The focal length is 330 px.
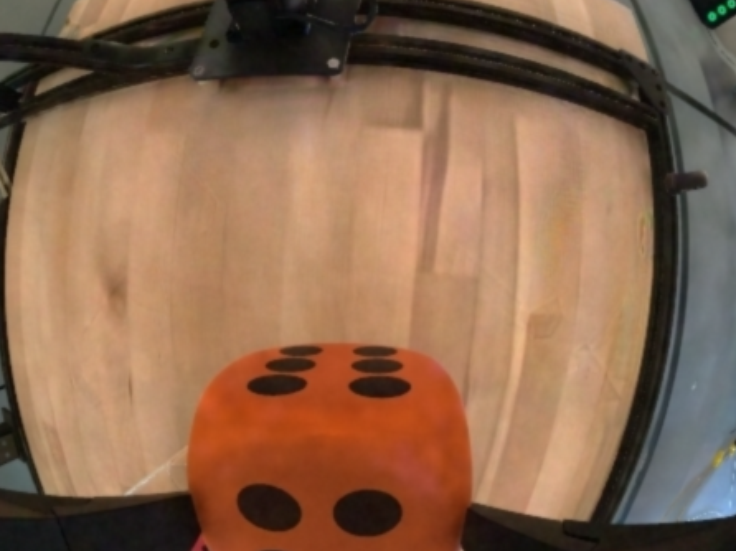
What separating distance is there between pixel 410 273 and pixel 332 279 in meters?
0.06

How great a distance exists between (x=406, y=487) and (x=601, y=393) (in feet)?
0.91

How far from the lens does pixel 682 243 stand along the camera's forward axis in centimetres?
111.2

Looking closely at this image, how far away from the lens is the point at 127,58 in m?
0.19

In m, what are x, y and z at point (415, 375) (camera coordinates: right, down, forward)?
(0.014, 0.030, 0.096)

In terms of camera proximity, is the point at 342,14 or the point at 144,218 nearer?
the point at 342,14

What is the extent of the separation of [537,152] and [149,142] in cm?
32.5

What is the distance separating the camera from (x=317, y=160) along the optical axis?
0.23m

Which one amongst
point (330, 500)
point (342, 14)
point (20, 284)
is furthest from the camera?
point (20, 284)

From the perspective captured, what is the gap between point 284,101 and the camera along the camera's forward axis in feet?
0.76

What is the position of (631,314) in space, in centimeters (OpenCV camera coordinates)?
(24.3, 3.4, 24.0)

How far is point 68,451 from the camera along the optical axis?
0.23 m

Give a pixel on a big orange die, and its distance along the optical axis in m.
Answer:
[302, 470], 0.066 m

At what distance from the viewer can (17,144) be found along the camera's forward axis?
9.21 inches

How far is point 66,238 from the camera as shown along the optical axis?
0.23 metres

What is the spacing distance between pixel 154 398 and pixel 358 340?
0.619ft

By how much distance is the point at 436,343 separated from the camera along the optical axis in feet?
0.78

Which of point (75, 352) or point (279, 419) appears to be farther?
point (75, 352)
